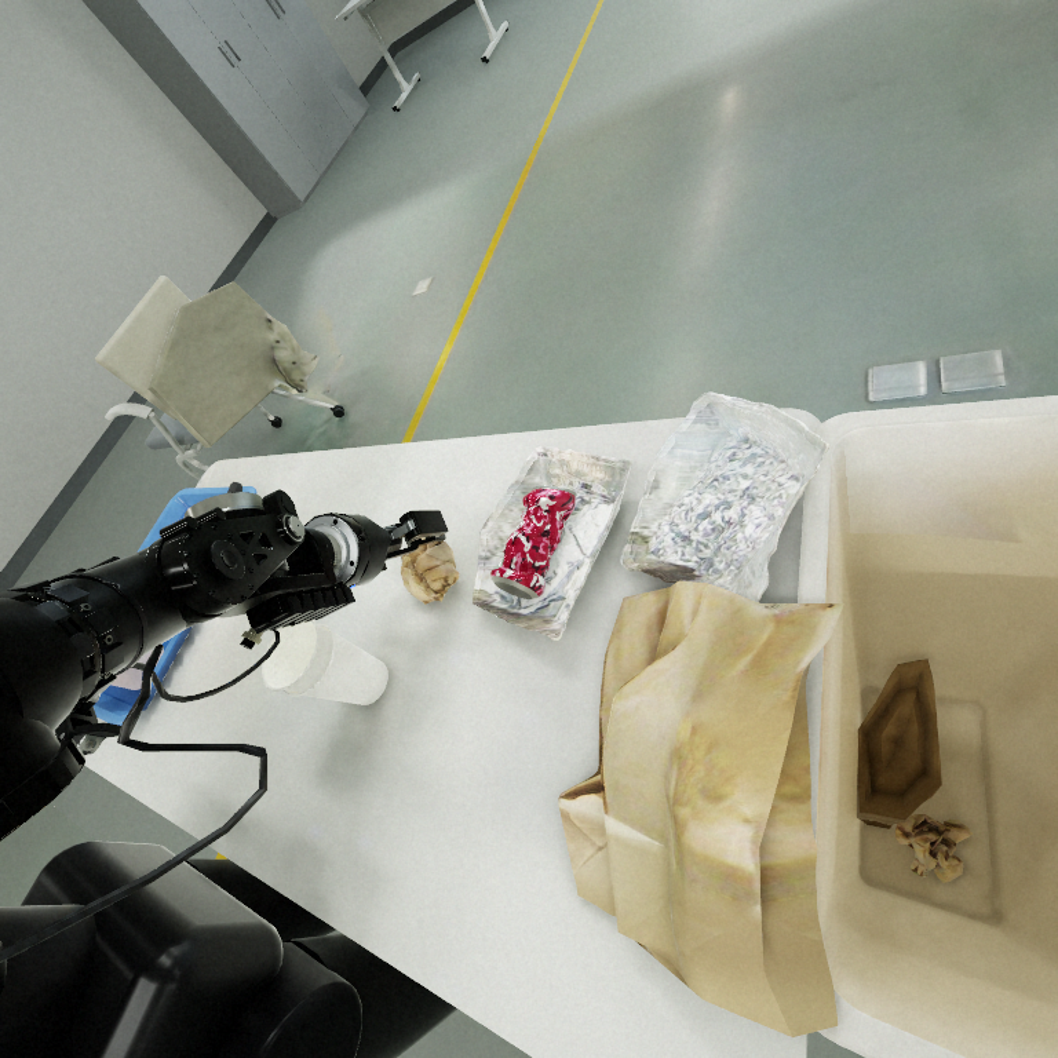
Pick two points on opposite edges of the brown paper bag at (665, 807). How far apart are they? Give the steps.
True size ≈ 19.3 cm
Endpoints: (559, 806), (811, 810)
Size in the image = √((811 - 559)² + (810 - 806)²) = 252 px
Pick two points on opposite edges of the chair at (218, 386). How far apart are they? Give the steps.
True size ≈ 68.2 cm
Endpoints: (170, 447), (273, 318)
Size in the image = √((273 - 170)² + (447 - 318)²) = 165 px
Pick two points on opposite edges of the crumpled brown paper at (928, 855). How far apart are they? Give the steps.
True size ≈ 9.1 cm
Endpoints: (923, 877), (936, 821)
Size in the image = √((936 - 923)² + (877 - 821)²) = 57 px
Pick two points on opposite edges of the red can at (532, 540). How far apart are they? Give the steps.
True size ≈ 12.9 cm
Endpoints: (512, 595), (552, 486)
Size in the image = √((552 - 512)² + (595 - 486)²) = 116 px
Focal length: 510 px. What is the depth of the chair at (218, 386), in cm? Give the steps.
Depth = focal length × true size / size in the image = 510 × 68.2 / 165 = 210.8 cm
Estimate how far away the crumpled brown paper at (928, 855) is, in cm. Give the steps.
Depth = focal length × true size / size in the image = 510 × 9.1 / 57 = 81.4 cm
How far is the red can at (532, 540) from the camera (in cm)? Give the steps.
Depth = focal length × true size / size in the image = 510 × 12.9 / 116 = 56.7 cm
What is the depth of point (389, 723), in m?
0.591
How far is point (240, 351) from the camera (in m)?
2.072
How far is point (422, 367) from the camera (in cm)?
241.0
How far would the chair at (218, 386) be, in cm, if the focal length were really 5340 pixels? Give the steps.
Depth = focal length × true size / size in the image = 5340 × 68.2 / 165 = 2207.2 cm
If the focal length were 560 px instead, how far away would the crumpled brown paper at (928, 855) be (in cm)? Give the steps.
Depth = focal length × true size / size in the image = 560 × 9.1 / 57 = 89.4 cm
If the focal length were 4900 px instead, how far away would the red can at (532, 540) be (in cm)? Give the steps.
Depth = focal length × true size / size in the image = 4900 × 12.9 / 116 = 544.9 cm
